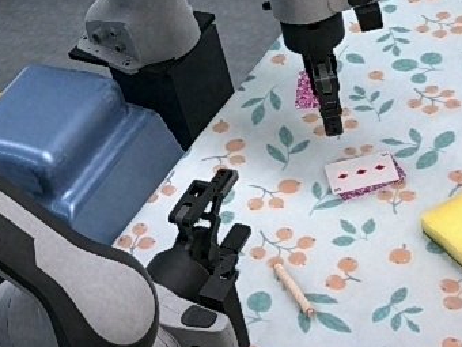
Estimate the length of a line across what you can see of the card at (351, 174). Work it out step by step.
True span ≈ 8.6 cm
Edges: (328, 180), (393, 164)
Span in pixels = √((393 - 328)² + (180 - 164)²) = 67 px
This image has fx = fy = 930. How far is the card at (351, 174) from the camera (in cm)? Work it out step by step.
Depth = focal length · true span / span in pixels = 930 · 8.6 / 67 = 119.4 cm
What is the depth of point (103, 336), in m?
0.726
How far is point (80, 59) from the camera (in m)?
1.624
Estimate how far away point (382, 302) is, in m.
1.062
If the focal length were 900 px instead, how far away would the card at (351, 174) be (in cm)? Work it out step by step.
Depth = focal length · true span / span in pixels = 900 · 8.6 / 67 = 115.5 cm
